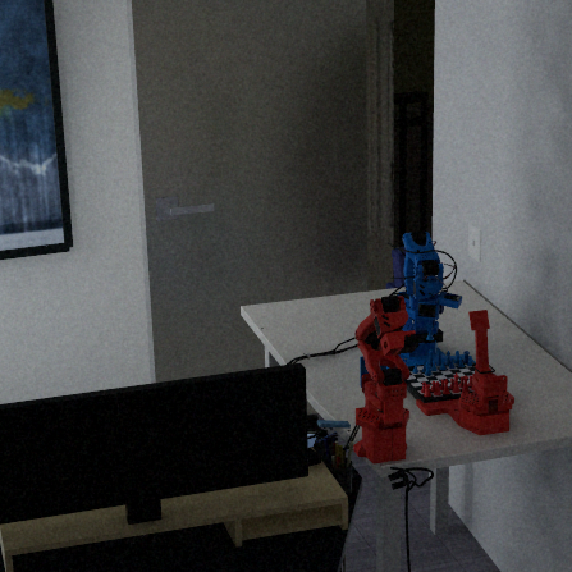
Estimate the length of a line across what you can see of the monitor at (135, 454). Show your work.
Real size ≈ 24.9 cm
Edge pixels: (126, 386), (145, 521)
Size in pixels = √((145 - 126)² + (521 - 386)²) = 136 px
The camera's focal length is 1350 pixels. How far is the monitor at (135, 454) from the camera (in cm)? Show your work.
Distance = focal length · real size / size in pixels = 1350 · 24.9 / 136 = 247.2 cm
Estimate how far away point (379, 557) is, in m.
2.830
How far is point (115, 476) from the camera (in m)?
2.365
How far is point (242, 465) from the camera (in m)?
2.416
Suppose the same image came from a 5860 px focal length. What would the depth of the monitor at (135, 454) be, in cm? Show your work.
Distance = focal length · real size / size in pixels = 5860 · 24.9 / 136 = 1072.9 cm
